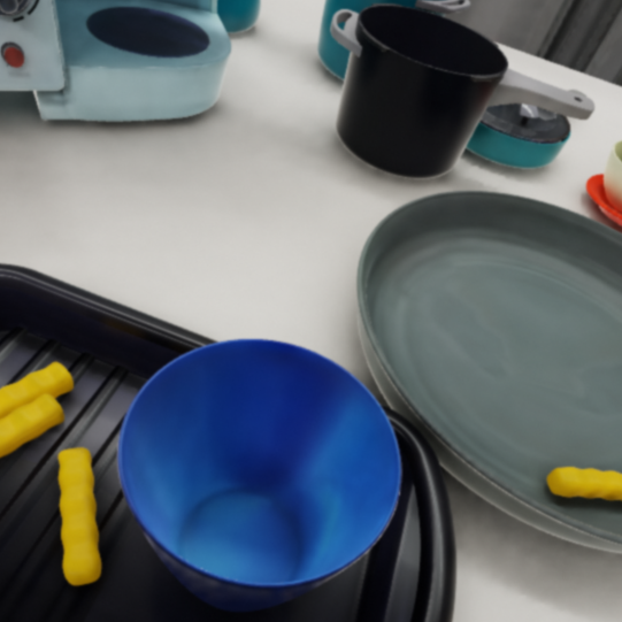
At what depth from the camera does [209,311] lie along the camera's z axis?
278 mm

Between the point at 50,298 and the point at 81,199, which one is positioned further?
the point at 81,199

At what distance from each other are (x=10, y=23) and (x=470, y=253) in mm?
311

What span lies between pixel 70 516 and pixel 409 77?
1.127 ft

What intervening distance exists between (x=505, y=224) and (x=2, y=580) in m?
0.362

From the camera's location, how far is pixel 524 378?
0.940ft

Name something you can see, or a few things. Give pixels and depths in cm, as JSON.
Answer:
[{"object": "grey round pan", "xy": [519, 319], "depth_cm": 32.4}, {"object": "black pot", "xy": [407, 93], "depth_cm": 38.1}, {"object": "blue cup", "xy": [251, 516], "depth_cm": 19.2}, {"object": "small teal frying pan", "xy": [527, 153], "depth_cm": 46.9}]

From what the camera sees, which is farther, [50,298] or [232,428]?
[50,298]

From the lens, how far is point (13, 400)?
194 millimetres

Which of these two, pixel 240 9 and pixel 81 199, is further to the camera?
pixel 240 9

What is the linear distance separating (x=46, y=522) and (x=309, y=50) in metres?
0.535

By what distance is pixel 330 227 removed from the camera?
1.184 ft

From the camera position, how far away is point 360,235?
0.362 meters

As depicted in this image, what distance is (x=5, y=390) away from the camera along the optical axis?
196 mm

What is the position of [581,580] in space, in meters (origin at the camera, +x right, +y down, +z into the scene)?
(0.123, 0.123, 0.209)

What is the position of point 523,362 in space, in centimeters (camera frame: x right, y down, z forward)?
(12.5, 3.4, 29.6)

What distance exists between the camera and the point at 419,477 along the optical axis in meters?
0.196

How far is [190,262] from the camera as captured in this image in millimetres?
303
